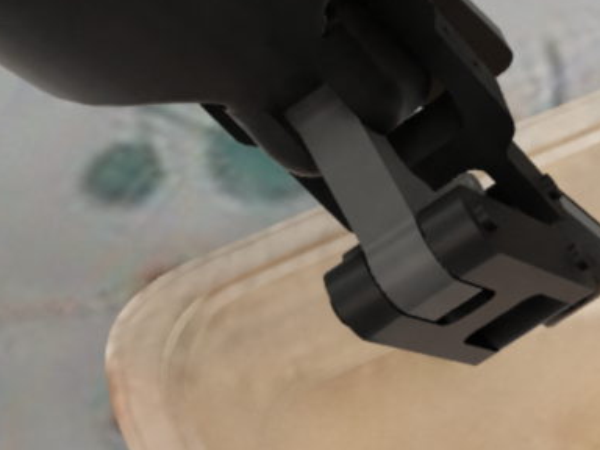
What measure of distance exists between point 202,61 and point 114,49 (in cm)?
1.3

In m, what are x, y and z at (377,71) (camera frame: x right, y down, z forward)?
(0.011, -0.023, 0.288)

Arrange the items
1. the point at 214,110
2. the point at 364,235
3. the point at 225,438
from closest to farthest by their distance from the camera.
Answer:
the point at 364,235
the point at 214,110
the point at 225,438

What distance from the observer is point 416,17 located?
12.11 inches

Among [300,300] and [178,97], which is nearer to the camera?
[178,97]

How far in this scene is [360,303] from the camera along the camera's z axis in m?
0.28

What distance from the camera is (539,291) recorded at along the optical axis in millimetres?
309

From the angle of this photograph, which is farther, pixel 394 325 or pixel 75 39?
pixel 394 325

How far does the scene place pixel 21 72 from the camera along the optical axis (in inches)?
11.10

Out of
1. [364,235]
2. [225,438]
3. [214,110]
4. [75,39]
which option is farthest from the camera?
[225,438]

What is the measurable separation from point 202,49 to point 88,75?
1.7 centimetres

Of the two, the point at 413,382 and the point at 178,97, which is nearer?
the point at 178,97

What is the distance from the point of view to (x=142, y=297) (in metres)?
0.46

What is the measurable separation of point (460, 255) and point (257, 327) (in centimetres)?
19.4

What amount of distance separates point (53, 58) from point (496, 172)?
0.09 metres

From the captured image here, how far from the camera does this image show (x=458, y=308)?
0.992 ft

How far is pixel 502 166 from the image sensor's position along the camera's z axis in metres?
0.33

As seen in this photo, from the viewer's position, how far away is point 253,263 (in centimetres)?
46.4

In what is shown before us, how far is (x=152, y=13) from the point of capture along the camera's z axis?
0.26m

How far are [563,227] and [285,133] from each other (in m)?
0.09

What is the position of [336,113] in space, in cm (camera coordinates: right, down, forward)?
(0.5, -1.6, 29.1)

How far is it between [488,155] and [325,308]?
153mm

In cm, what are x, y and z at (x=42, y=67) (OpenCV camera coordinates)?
(-3.6, -2.2, 27.5)
